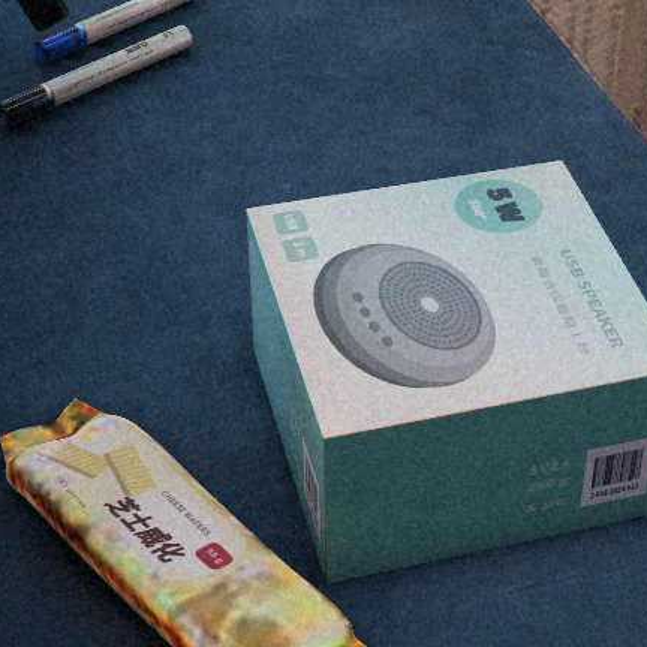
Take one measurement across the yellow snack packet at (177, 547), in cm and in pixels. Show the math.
Real size ≈ 6.1 cm
Opposite edges: (127, 603), (218, 503)
Apparent size = √((218 - 127)² + (603 - 503)²) = 135 px
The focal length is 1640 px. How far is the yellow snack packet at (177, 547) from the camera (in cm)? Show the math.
Depth = focal length · real size / apparent size = 1640 · 6.1 / 135 = 74.1 cm
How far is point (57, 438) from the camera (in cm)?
78.6
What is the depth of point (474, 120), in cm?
102.3
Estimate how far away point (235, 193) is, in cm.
95.7
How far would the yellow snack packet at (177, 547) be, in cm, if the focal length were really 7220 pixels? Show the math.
Depth = focal length · real size / apparent size = 7220 · 6.1 / 135 = 326.2 cm
